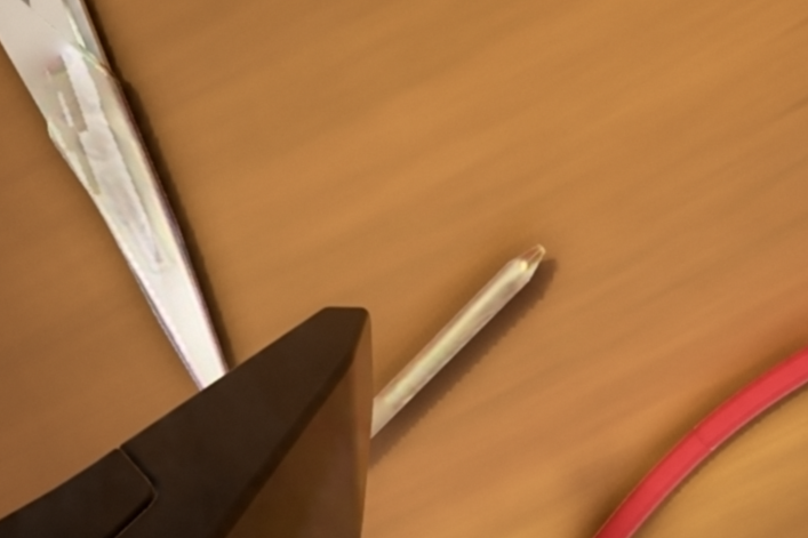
- How far left/right must the TCP travel to sit in line with the red wire seen at (741, 403)? Report lengths in millimetres.
= right 29
- how to center the jaws on the scissors seen at (58, 73)? left or right, up or down, how much
Report lengths in millimetres.
= left 69, up 6
- Find the offset of point (671, 473) from the fingertip point, expressed in the gripper frame. Report lengths in millimetres.
= right 20, down 57, forward 67
